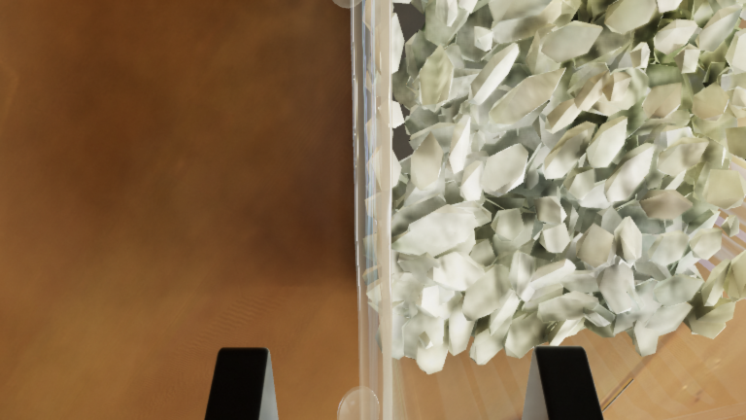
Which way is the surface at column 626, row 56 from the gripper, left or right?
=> right
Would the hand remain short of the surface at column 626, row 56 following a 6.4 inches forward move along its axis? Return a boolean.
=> false
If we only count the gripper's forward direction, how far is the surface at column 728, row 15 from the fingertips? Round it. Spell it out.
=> four inches
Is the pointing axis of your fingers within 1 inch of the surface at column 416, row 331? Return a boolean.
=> false
